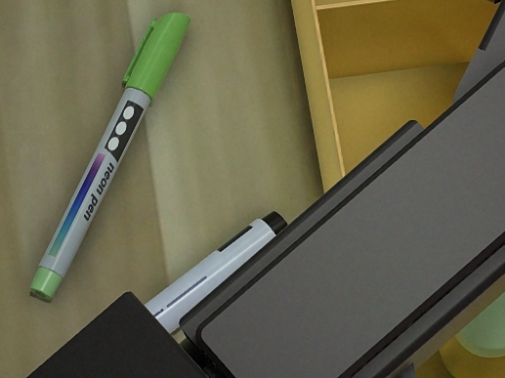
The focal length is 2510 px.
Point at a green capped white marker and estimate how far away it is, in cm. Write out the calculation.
Position in the image: (78, 225)
Endpoints: (39, 296), (140, 90)
Apparent span = √((140 - 39)² + (296 - 90)²) = 229 px
Physical span ≈ 10.0 cm
Depth = focal length · physical span / apparent span = 2510 · 10.0 / 229 = 109.6 cm
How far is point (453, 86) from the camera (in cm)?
108.7
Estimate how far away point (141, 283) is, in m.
1.057
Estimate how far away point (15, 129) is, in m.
1.080
